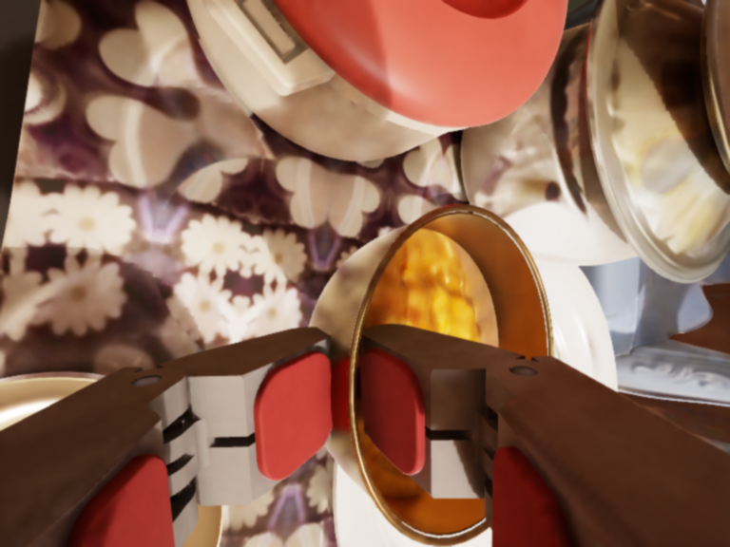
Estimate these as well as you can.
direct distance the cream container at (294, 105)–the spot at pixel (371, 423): 15 centimeters
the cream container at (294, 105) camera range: 18 centimeters
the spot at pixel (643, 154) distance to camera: 19 centimeters
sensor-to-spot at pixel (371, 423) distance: 12 centimeters
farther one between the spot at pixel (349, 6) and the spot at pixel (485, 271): The spot at pixel (485, 271)
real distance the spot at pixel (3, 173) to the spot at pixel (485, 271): 36 centimeters
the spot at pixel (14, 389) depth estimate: 15 centimeters
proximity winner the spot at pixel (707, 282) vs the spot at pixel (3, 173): The spot at pixel (3, 173)
